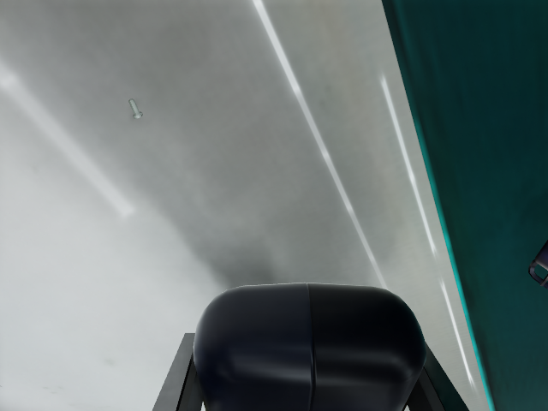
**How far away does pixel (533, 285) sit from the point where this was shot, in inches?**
6.7 inches

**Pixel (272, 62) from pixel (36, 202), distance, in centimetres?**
9.7 centimetres

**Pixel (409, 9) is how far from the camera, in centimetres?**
10.1 centimetres

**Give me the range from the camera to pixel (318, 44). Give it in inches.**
4.1 inches

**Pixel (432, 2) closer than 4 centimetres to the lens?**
No

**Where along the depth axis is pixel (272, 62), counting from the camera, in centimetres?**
10.7 centimetres

